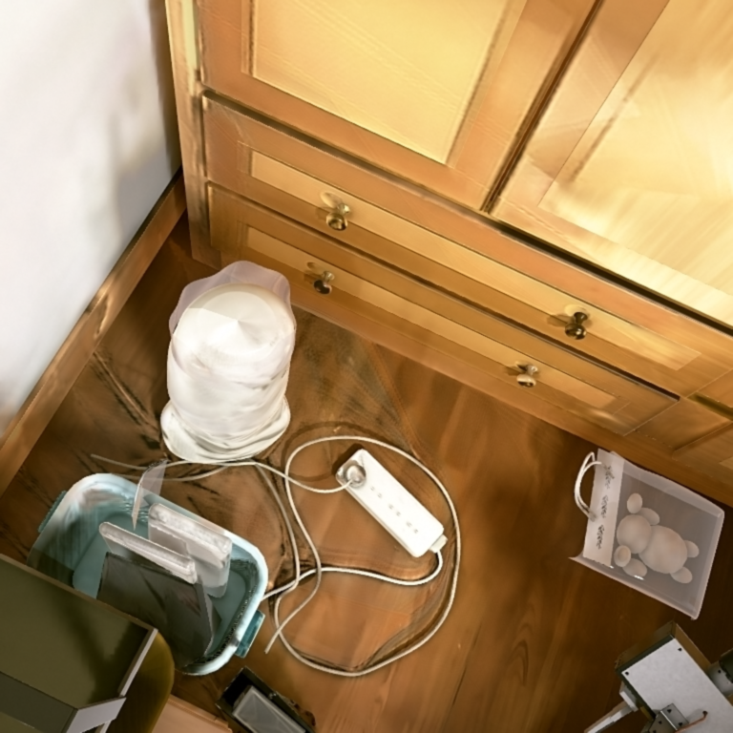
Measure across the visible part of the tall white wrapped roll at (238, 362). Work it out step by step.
Physical size ≈ 15.8 cm
Endpoints: (168, 357), (289, 366)
Size in pixels = √((289 - 168)² + (366 - 357)²) = 121 px
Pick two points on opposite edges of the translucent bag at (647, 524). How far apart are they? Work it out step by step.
Physical size ≈ 20.1 cm
Endpoints: (619, 581), (670, 480)
Size in pixels = √((670 - 619)² + (581 - 480)²) = 113 px
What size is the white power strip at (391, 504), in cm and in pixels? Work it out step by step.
Physical size ≈ 21.2 cm
Endpoints: (347, 460), (437, 551)
Size in pixels = √((437 - 347)² + (551 - 460)²) = 128 px
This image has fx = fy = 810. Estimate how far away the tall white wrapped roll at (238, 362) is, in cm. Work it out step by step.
Distance from the camera = focal length × physical size / size in pixels = 810 × 15.8 / 121 = 105.8 cm
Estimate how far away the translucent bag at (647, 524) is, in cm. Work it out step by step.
Distance from the camera = focal length × physical size / size in pixels = 810 × 20.1 / 113 = 144.1 cm
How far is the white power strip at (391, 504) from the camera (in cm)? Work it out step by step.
Distance from the camera = focal length × physical size / size in pixels = 810 × 21.2 / 128 = 134.2 cm
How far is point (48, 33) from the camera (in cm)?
86.1
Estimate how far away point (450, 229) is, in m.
1.052
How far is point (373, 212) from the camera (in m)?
1.088
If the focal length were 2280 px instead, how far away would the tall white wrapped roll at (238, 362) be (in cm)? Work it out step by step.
Distance from the camera = focal length × physical size / size in pixels = 2280 × 15.8 / 121 = 297.7 cm
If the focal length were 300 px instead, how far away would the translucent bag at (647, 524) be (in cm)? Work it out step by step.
Distance from the camera = focal length × physical size / size in pixels = 300 × 20.1 / 113 = 53.4 cm
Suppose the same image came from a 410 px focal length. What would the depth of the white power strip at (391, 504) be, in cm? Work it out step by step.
Distance from the camera = focal length × physical size / size in pixels = 410 × 21.2 / 128 = 67.9 cm
